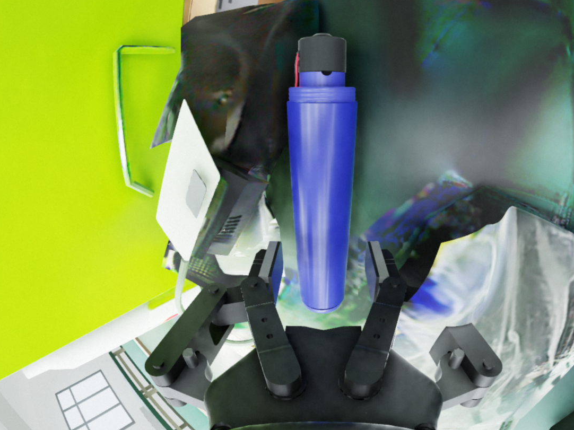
I'm about to grab the blue tube @ column 324, row 187. How wide is it? Approx. 1.4 in.
What distance is the blue tube @ column 324, row 187 from the camera at? Approx. 6.5 in.
